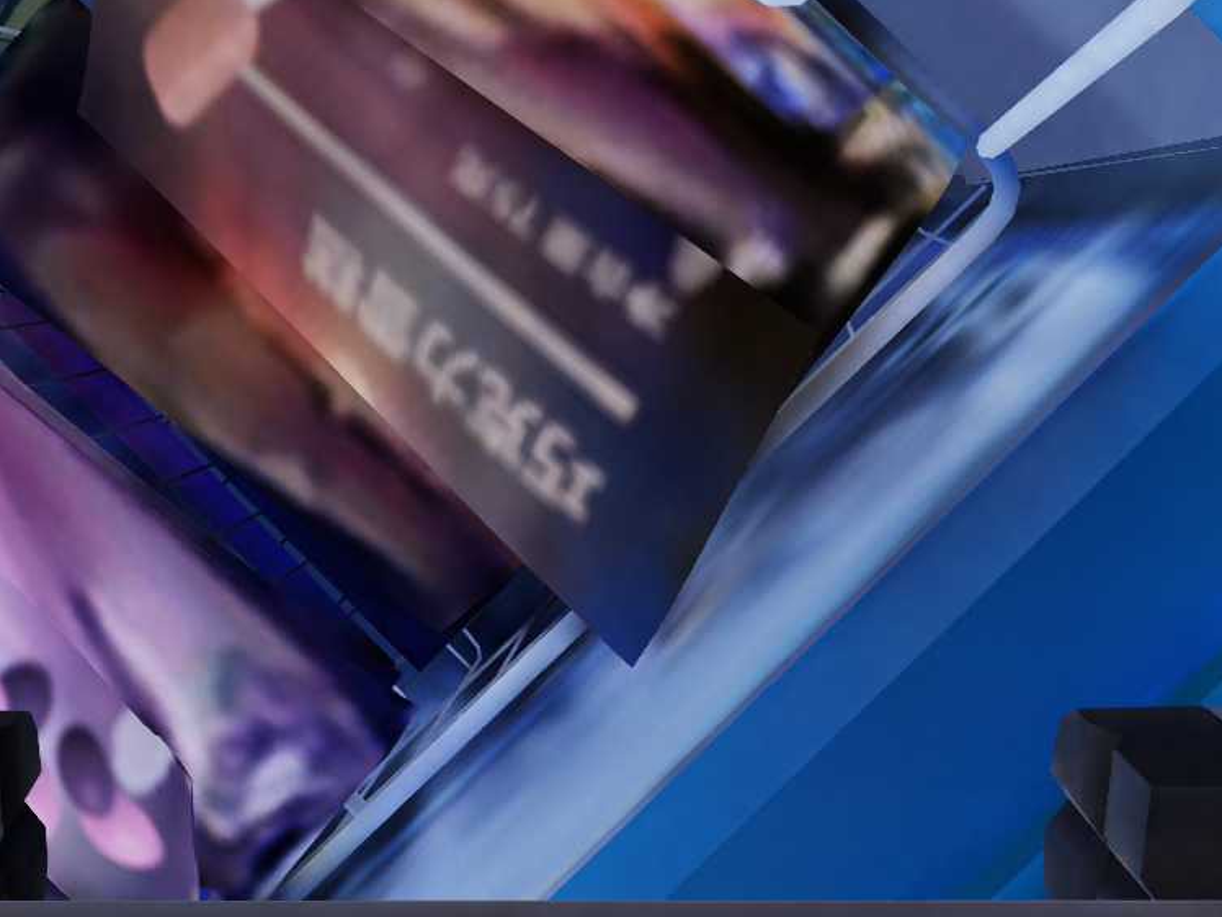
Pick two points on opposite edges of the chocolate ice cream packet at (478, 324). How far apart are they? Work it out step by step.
Real size ~ 16.6 cm
Edges: (90, 46), (728, 503)
Apparent size = sqrt((728 - 90)**2 + (503 - 46)**2) = 785 px
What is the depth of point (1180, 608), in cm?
21.5
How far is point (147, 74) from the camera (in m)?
0.35
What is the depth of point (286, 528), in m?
0.40
